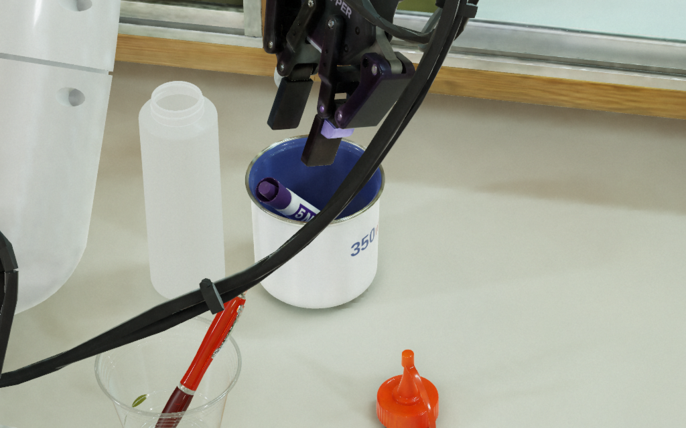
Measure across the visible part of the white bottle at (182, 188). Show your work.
Physical size ~ 5.3 cm
Edges: (144, 192), (220, 186)
Apparent size = sqrt((220 - 144)**2 + (192 - 186)**2) = 76 px
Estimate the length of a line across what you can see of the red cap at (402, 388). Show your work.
Physical size ~ 3.8 cm
Edges: (379, 388), (436, 388)
Apparent size = 436 - 379 = 57 px
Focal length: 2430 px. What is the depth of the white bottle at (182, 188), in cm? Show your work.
Distance = focal length * physical size / apparent size = 2430 * 5.3 / 76 = 169.5 cm
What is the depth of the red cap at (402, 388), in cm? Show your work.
Distance = focal length * physical size / apparent size = 2430 * 3.8 / 57 = 162.0 cm
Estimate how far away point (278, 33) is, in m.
1.580
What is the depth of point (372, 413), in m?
1.636
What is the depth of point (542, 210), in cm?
179.2
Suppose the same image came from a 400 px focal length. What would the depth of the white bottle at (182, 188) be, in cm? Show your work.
Distance = focal length * physical size / apparent size = 400 * 5.3 / 76 = 27.9 cm
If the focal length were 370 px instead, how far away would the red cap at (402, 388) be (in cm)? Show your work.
Distance = focal length * physical size / apparent size = 370 * 3.8 / 57 = 24.7 cm
